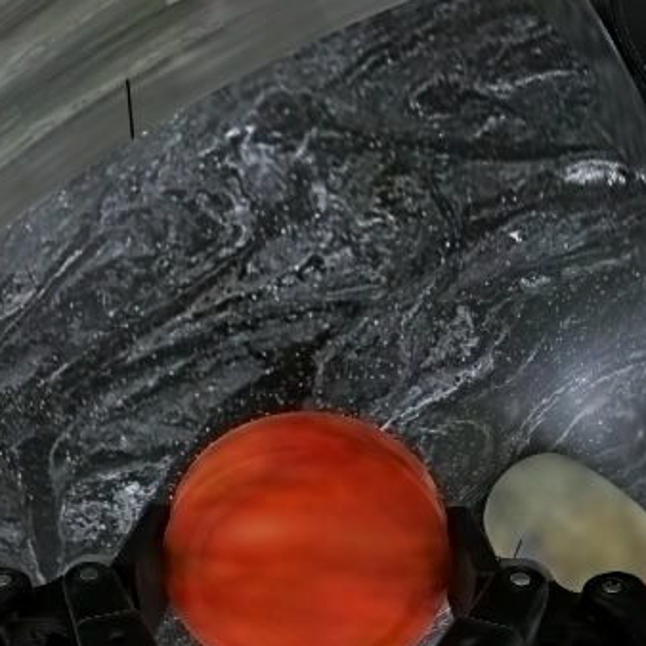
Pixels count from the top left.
Prompt: distance camera point x=627, y=94
[A] 9 centimetres
[B] 13 centimetres
[C] 19 centimetres
[D] 27 centimetres
Response: D

Prompt: From where this photo was taken, how far away is point x=480, y=413?
[A] 29 centimetres
[B] 43 centimetres
[C] 20 centimetres
Response: A

Prompt: Camera-to-point x=270, y=572 range?
[A] 7 centimetres
[B] 12 centimetres
Response: B

Prompt: hey which is further back, point x=46, y=65 or point x=134, y=346
[A] point x=46, y=65
[B] point x=134, y=346
Response: A

Prompt: Point x=310, y=597 and point x=545, y=92: which one is nearer to the camera?
[A] point x=310, y=597
[B] point x=545, y=92
Response: A

